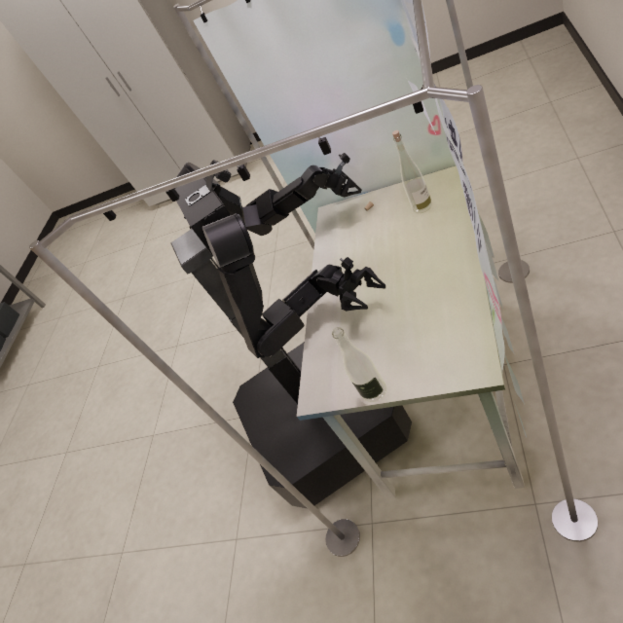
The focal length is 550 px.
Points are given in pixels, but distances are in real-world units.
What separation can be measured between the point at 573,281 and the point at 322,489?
1.416m

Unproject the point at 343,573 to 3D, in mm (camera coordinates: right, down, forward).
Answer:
(117, 972, 2046)

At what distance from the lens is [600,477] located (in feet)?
6.211

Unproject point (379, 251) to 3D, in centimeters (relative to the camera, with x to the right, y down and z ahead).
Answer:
(24.1, -21.3, 196.8)

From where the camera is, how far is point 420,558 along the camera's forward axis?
1.969 m

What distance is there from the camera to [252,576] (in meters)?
2.185

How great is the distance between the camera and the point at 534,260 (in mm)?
2607

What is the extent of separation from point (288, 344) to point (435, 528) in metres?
1.248

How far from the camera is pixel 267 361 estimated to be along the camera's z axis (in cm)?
201.6

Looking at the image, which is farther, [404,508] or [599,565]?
[404,508]

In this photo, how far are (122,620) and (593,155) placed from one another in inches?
123.89

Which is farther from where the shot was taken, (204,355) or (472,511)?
(204,355)

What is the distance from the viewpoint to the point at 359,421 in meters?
2.151

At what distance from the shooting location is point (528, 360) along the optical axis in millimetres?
2288

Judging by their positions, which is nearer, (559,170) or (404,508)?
(404,508)

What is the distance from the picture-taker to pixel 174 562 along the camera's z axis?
2.374 m

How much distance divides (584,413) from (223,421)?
1.372 m
